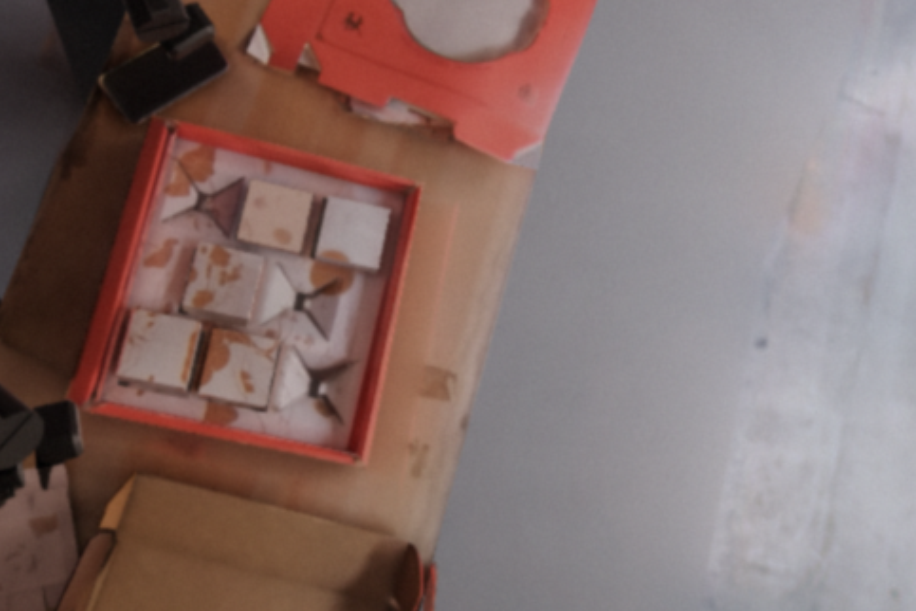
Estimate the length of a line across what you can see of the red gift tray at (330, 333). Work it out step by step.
Actual size ~ 38.3 cm
Opposite edges: (214, 438), (281, 146)
Size in pixels = sqrt((281 - 214)**2 + (438 - 146)**2) = 300 px
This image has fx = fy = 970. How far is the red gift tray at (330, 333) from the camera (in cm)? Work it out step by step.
Depth = focal length * actual size / size in pixels = 970 * 38.3 / 300 = 123.8 cm
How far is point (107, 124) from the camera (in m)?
1.28
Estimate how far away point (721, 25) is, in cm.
238.8
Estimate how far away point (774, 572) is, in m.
2.13
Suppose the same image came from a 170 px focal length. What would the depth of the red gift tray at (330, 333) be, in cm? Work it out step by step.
Depth = focal length * actual size / size in pixels = 170 * 38.3 / 300 = 21.7 cm
